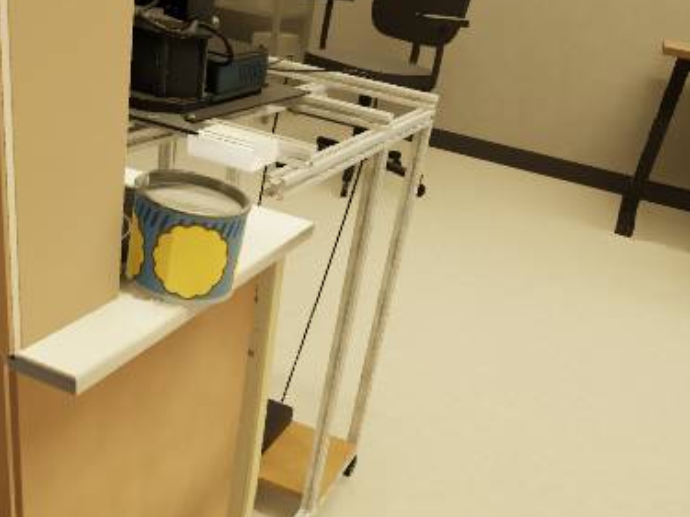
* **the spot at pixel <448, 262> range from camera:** 2.56 metres
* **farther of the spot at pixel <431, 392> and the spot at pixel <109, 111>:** The spot at pixel <431, 392>
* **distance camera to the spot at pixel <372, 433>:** 1.52 metres
